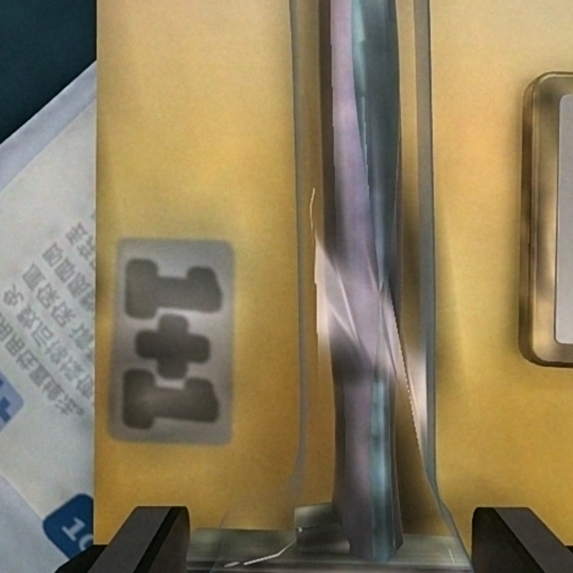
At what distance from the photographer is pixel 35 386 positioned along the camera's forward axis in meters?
0.093

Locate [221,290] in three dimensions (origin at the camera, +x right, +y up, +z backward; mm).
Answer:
(-10, -1, -74)

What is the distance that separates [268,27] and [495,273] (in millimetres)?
50

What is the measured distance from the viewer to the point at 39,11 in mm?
115

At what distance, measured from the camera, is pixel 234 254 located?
74 millimetres

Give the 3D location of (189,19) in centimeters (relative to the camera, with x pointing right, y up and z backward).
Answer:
(-1.4, 3.9, -7.3)

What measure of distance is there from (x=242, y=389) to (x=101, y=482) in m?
0.026

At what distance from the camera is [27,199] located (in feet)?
0.319

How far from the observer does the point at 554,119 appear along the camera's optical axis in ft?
0.220

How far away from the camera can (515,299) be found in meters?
0.072

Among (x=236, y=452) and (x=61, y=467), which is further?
(x=61, y=467)

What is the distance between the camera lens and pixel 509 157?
0.071 m

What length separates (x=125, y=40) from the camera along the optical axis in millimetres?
73

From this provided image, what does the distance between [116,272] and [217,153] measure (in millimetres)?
23

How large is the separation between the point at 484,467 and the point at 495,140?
0.161ft

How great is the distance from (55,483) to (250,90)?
8.2 cm

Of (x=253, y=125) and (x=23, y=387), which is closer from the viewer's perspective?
(x=253, y=125)

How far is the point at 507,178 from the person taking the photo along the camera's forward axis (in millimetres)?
72

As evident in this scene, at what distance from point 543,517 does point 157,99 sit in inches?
3.37

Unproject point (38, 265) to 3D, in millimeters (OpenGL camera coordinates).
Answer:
(-46, 4, -92)

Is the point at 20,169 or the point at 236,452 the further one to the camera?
the point at 20,169
